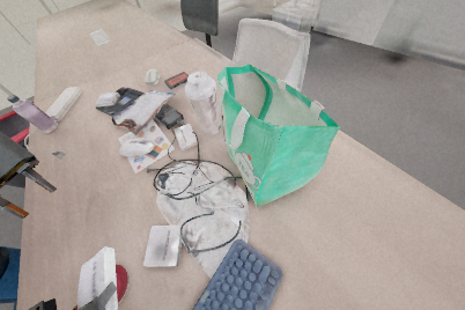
Query: Before the grasp: does the green tote bag @ [270, 109] fit within a 0.5 m grip aperture?
Result: yes
Query: distance from camera to the translucent plastic bag @ [199, 234] (m)? Just the number.
Result: 0.463
